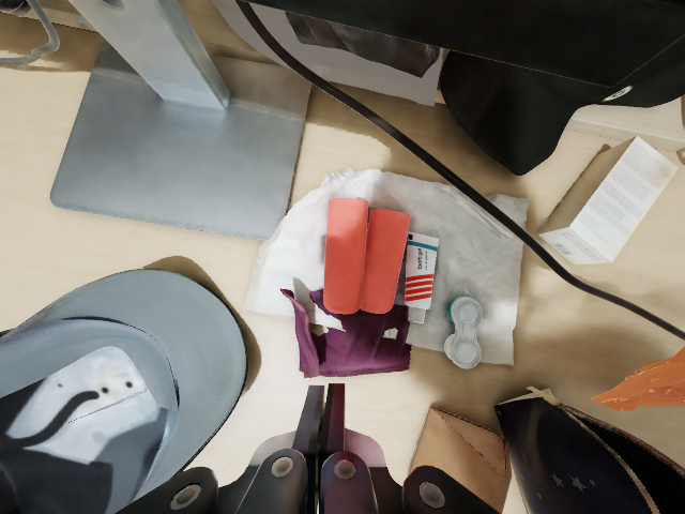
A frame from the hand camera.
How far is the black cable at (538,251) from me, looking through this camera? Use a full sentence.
In this image, the depth of the black cable at (538,251) is roughly 0.155m.
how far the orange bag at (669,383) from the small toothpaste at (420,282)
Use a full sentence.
The orange bag at (669,383) and the small toothpaste at (420,282) are 0.194m apart.
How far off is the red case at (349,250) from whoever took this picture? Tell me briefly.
The depth at the red case at (349,250) is 0.193m.
